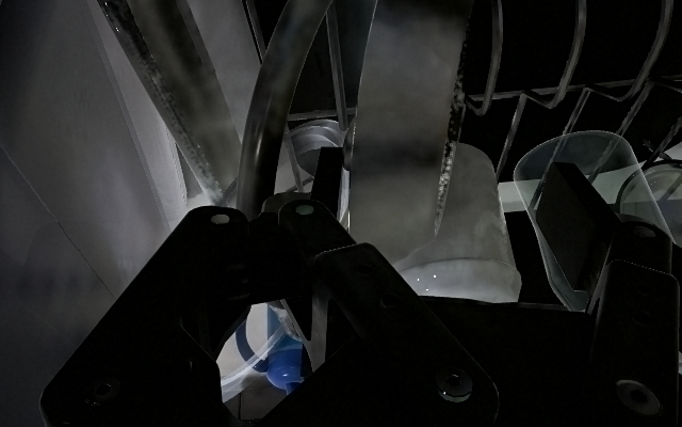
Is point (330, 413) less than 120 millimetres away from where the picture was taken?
Yes.
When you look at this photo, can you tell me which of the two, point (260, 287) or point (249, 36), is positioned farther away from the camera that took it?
point (249, 36)
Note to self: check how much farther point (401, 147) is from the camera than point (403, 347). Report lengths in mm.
74
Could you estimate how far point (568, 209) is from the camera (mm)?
143
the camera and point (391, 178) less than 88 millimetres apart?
No.
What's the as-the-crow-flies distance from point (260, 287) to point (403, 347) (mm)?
49
